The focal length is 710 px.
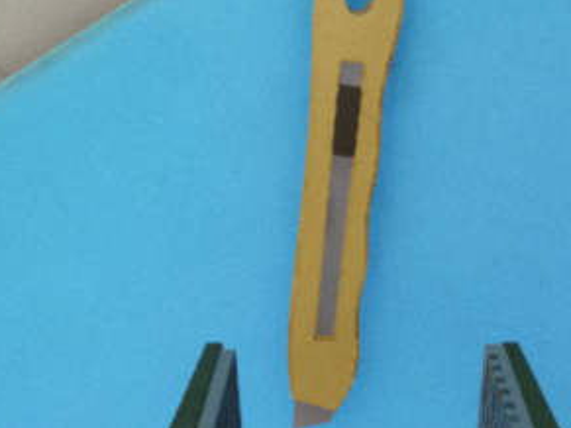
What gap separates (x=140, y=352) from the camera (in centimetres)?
22.3

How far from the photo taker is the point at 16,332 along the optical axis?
8.73 inches

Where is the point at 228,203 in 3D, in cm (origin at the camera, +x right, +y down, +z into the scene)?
(-1.6, -0.3, 20.1)

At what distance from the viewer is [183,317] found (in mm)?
217

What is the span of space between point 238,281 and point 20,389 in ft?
0.263

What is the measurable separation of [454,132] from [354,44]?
0.039 metres

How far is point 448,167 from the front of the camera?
19.4cm

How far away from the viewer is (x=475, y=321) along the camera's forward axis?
213 millimetres

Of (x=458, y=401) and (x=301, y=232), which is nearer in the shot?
(x=301, y=232)

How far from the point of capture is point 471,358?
8.60 inches

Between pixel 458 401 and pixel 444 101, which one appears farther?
pixel 458 401

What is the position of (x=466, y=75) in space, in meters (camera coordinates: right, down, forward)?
(0.048, -0.036, 0.183)

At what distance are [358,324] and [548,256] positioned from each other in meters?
0.060

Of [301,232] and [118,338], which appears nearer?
[301,232]

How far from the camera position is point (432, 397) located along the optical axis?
22.5cm

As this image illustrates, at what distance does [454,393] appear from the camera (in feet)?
0.736

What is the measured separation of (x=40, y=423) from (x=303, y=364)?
0.299 ft
